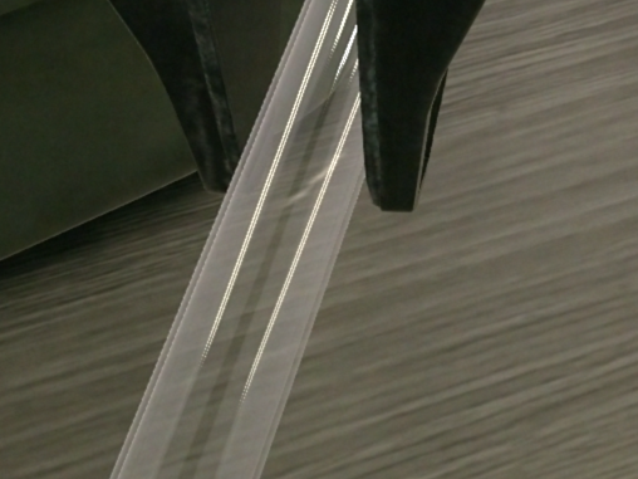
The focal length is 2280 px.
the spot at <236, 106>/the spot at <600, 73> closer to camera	The spot at <236, 106>
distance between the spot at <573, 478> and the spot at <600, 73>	153 mm
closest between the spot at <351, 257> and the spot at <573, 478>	The spot at <573, 478>
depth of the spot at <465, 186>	487 mm
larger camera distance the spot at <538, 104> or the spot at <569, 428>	The spot at <538, 104>
